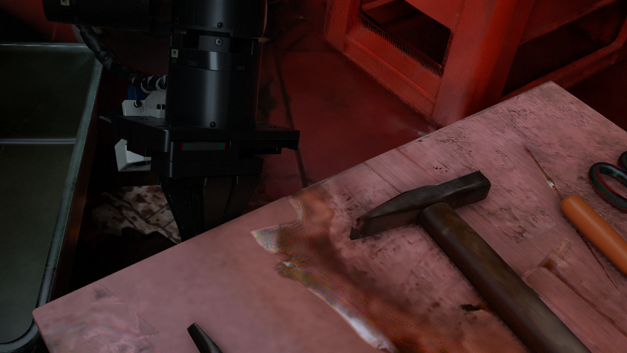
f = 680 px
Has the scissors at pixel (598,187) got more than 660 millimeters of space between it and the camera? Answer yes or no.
no
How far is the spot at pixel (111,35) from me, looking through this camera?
roughly 820 millimeters
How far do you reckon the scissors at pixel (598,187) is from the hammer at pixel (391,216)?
roughly 160 millimeters
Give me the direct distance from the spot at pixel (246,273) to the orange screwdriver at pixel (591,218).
roughly 224 millimeters
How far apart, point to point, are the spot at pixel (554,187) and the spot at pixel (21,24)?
roughly 767 millimeters
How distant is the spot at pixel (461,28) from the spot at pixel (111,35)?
roughly 419 millimeters
